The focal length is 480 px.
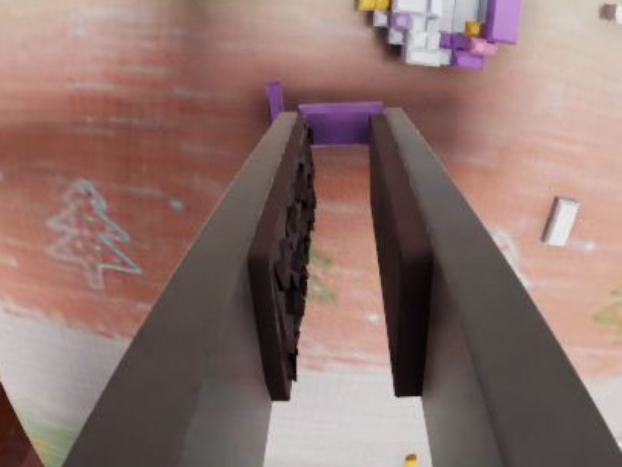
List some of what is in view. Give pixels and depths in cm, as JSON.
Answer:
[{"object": "purple brick", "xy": [341, 115], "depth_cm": 8.8}, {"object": "long white brick", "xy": [561, 205], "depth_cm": 13.5}]

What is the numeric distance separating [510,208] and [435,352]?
11.5cm

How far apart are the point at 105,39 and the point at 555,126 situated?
0.139 m

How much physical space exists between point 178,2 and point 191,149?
0.044 meters

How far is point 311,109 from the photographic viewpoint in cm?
8.8

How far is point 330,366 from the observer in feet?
0.578

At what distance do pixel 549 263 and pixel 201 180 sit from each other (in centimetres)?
11.9

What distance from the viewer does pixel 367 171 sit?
5.49 inches

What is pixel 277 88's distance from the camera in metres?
0.126

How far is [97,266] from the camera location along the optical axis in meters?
0.163

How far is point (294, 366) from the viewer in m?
0.051

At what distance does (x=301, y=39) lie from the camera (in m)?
0.123

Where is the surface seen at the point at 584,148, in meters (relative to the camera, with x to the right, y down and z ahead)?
(0.086, -0.026, 0.130)

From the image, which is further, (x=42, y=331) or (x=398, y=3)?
(x=42, y=331)

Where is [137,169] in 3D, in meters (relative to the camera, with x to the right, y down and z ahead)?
(-0.056, -0.020, 0.144)

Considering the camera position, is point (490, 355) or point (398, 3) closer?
point (490, 355)

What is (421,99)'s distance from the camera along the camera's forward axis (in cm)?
12.8

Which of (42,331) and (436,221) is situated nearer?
(436,221)
